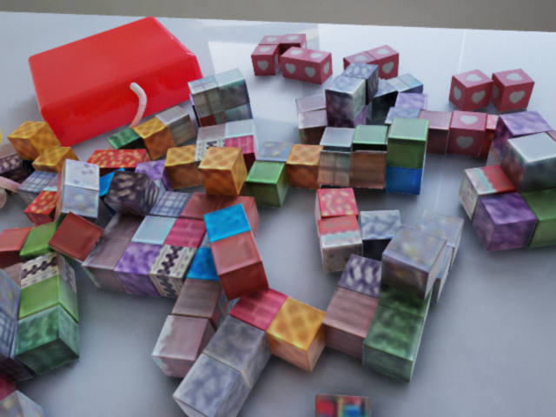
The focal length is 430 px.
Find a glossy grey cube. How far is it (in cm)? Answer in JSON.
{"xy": [536, 170], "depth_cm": 20.7}
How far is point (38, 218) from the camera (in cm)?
26.6
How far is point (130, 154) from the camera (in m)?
0.294
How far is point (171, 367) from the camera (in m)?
0.187
